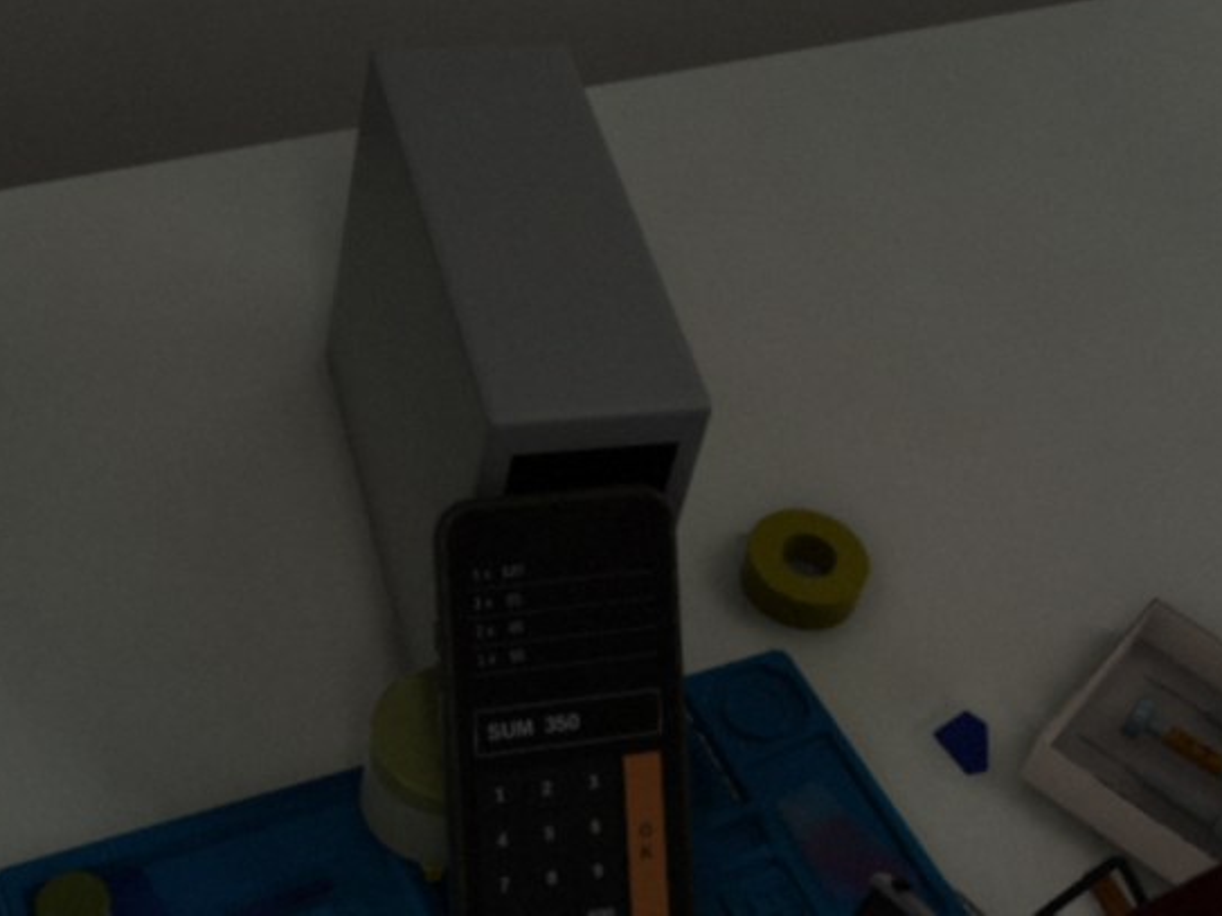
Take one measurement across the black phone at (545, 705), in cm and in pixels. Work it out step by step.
Physical span ≈ 8.1 cm
Edges: (438, 711), (683, 698)
Span in the image = sqrt((683 - 438)^2 + (711 - 698)^2) = 245 px
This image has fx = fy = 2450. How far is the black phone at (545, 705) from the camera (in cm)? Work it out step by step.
Depth = focal length * physical span / span in the image = 2450 * 8.1 / 245 = 81.0 cm
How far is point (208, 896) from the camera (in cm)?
79.1
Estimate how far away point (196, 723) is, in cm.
84.3
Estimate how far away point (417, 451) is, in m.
0.85
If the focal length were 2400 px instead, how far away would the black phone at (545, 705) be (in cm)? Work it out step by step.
Depth = focal length * physical span / span in the image = 2400 * 8.1 / 245 = 79.3 cm
